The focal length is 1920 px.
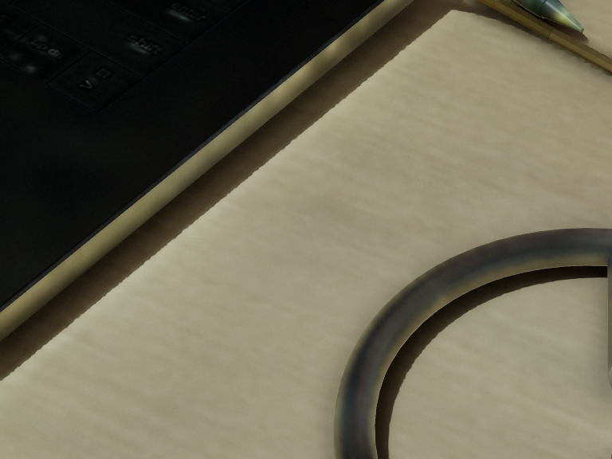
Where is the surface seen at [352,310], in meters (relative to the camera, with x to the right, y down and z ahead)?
(0.012, 0.020, 0.485)

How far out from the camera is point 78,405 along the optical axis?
1.511 feet

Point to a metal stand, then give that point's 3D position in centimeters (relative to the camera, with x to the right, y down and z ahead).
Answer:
[508,256], at (5.1, 0.7, 48.6)

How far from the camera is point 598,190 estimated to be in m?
0.519

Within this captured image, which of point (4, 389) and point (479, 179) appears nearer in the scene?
point (4, 389)

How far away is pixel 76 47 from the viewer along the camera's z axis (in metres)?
0.529

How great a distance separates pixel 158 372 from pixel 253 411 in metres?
0.026

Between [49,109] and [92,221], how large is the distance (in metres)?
0.045

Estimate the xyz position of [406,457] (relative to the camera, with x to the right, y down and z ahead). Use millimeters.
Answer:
(24, 54, 452)

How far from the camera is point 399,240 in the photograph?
0.504 meters

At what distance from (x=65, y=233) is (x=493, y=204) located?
0.116 m

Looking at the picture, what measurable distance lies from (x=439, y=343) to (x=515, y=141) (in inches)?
3.16

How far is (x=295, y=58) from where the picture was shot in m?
0.528

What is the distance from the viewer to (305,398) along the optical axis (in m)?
0.464

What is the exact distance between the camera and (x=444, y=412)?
46.2 centimetres

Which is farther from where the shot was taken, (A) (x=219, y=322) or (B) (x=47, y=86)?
(B) (x=47, y=86)

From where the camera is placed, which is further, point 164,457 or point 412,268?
point 412,268

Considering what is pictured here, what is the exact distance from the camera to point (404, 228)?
50.7cm
